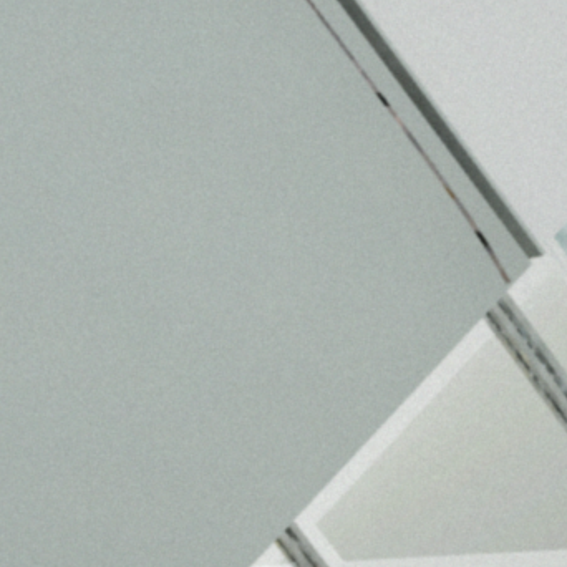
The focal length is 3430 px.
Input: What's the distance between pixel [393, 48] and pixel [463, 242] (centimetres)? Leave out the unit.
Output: 23
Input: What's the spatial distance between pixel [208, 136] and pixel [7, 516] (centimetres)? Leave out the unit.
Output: 47
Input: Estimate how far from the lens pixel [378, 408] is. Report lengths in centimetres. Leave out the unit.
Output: 373
